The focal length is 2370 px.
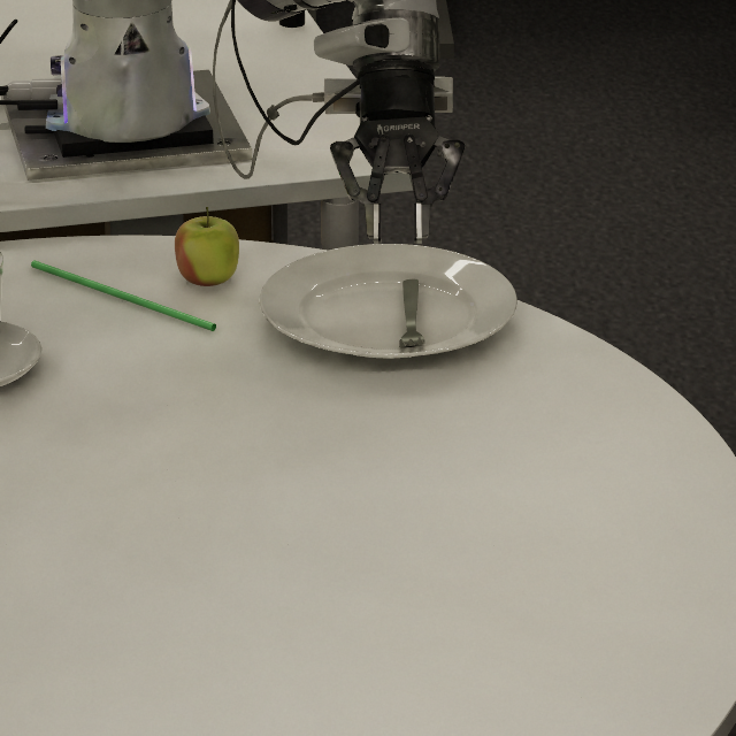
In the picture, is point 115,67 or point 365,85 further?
point 115,67

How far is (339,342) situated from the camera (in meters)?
2.311

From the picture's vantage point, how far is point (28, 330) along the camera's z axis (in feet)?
7.571

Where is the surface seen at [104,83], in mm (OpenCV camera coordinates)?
(-292, -314, 2621)

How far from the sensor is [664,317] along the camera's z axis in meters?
4.045

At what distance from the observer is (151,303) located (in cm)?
239.6

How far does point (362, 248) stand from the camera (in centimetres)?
245.9

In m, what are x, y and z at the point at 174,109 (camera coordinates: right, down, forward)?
(-0.217, -0.289, 2.658)

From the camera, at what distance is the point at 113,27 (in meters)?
2.592

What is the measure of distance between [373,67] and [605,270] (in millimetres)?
1921

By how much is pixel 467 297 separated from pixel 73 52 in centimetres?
56.5

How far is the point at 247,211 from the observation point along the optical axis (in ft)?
9.222

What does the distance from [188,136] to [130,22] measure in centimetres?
14.9

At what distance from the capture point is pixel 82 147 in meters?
2.637

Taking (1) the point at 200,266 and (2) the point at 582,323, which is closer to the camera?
(1) the point at 200,266

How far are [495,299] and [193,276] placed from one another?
1.027 ft

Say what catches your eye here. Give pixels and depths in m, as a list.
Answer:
- silver fork (411, 306): 2.356 m
- large white plate (296, 297): 2.378 m
- green straw (155, 308): 2.391 m

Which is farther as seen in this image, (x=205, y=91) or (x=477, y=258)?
(x=477, y=258)
